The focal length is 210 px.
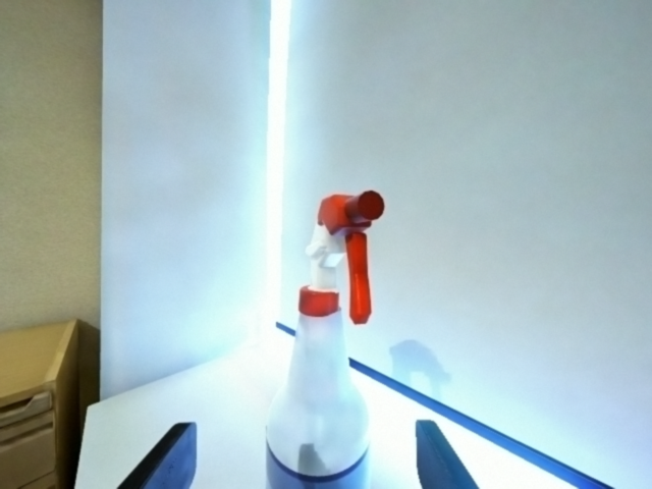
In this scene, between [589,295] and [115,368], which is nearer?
[589,295]

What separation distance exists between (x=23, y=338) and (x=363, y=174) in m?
1.187

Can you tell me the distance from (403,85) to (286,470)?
49.1 cm

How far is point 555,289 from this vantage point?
0.226 metres

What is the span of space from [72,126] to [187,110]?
832 millimetres

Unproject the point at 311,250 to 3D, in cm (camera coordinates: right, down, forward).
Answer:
(-1.1, 0.4, 15.8)

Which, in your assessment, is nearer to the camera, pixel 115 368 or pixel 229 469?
pixel 229 469

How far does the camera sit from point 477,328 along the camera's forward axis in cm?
27.5

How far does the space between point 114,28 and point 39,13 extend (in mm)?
928

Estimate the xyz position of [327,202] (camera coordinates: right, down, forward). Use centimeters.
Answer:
(0.1, -2.5, 12.4)

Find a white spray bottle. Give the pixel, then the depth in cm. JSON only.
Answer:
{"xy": [335, 441], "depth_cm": 13.3}

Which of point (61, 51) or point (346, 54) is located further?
point (61, 51)

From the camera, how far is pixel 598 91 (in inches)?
8.13

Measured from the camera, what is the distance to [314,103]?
1.659 feet

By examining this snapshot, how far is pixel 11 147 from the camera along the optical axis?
72.9cm

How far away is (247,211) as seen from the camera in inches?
21.47

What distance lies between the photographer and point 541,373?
23.3 centimetres

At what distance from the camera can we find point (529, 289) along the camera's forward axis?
24.1 centimetres
